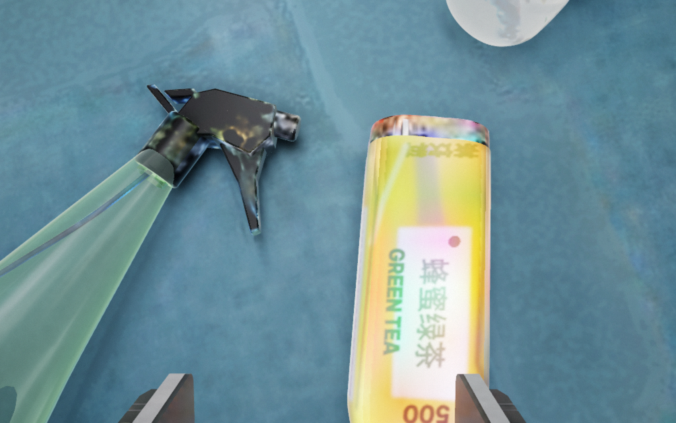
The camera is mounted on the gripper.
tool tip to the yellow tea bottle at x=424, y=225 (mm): 100
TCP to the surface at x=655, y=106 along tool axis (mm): 161
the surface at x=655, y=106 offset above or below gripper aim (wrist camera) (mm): up: 107
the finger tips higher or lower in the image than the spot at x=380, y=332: lower
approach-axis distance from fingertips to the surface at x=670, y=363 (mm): 110
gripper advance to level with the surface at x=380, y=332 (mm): 61
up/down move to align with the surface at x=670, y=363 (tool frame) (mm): down: 31
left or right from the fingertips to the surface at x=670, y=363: right
